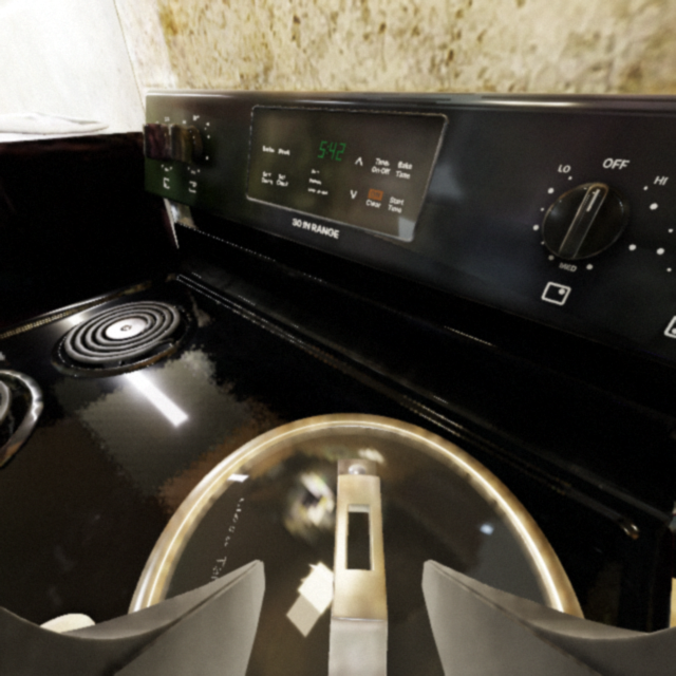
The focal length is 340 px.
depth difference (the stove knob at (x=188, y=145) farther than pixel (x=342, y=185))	11.7 centimeters
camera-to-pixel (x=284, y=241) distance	50.0 centimeters
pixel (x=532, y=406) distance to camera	32.1 centimeters
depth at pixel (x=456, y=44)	30.4 centimeters
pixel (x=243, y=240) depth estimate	54.4 centimeters
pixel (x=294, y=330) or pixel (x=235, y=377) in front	Pixel (x=235, y=377)
